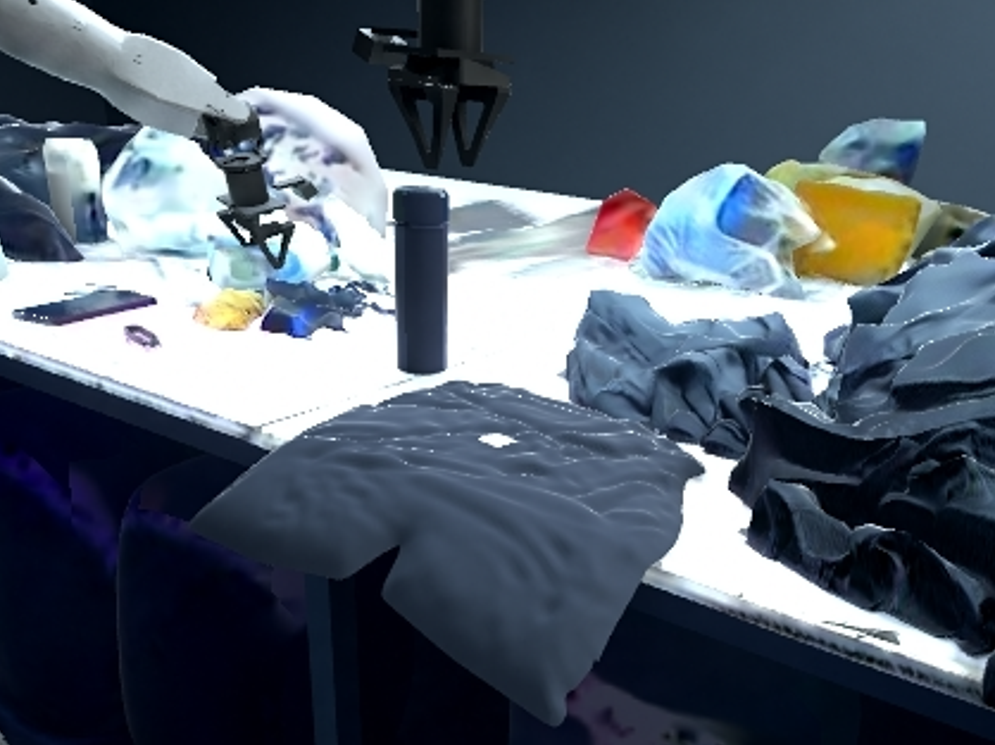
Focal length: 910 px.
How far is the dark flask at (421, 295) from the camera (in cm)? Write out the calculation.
Physical span: about 22.8 cm
Opposite edges: (421, 186), (421, 376)
Span in pixels = 376 - 186 = 190 px
Distance from the camera = focal length * physical span / span in pixels = 910 * 22.8 / 190 = 109.2 cm
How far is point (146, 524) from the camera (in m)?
1.219
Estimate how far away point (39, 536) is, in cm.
136.8
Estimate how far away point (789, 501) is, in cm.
74.1
